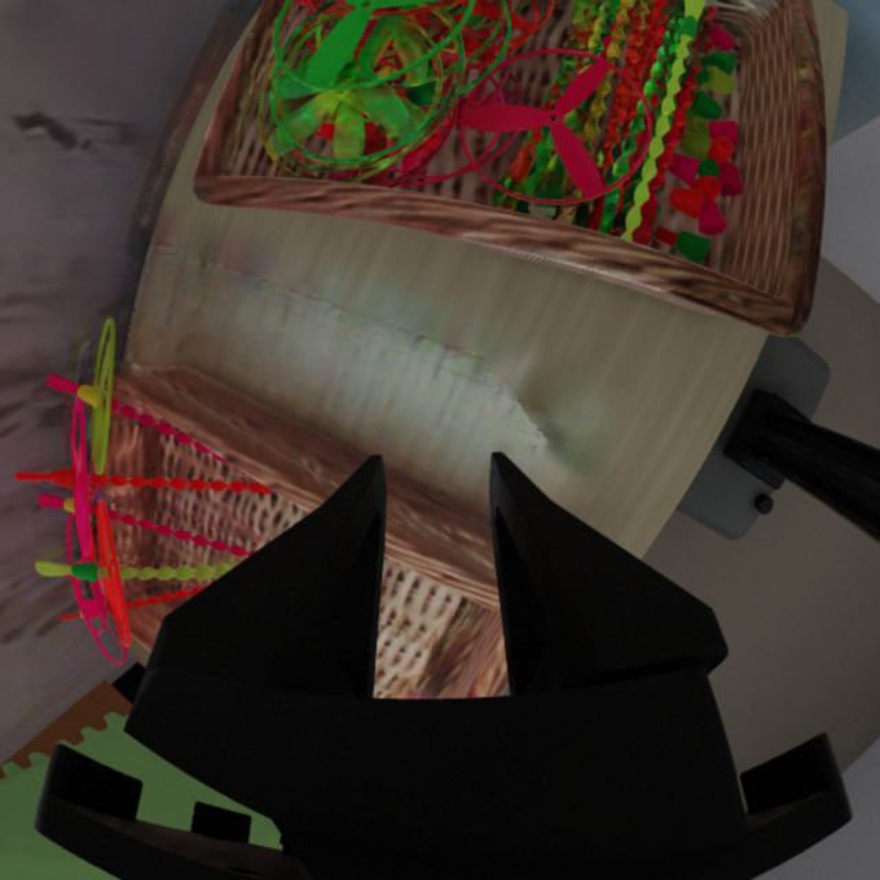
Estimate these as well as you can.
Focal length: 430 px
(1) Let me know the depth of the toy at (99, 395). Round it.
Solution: ~27 cm.
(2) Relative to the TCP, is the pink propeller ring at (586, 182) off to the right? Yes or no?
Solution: Yes.
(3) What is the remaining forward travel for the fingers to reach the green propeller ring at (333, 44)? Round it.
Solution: ~18 cm.
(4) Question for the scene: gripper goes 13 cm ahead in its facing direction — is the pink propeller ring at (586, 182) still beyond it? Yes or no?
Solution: Yes.
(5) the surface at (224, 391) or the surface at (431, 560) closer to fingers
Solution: The surface at (431, 560).
